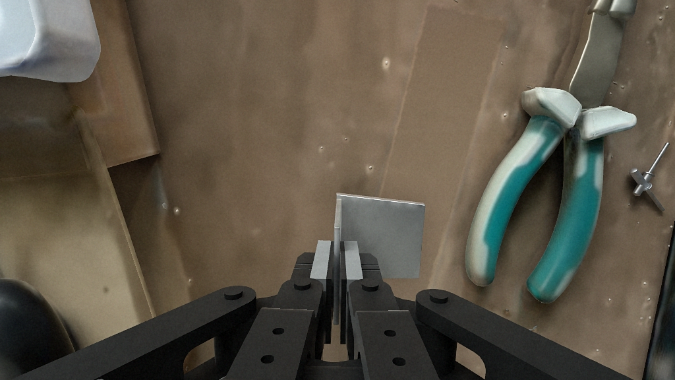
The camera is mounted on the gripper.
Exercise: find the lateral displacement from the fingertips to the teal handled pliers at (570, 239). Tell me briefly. Approximately 12.2 cm right.
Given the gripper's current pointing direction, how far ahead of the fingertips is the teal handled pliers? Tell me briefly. Approx. 5.7 cm.
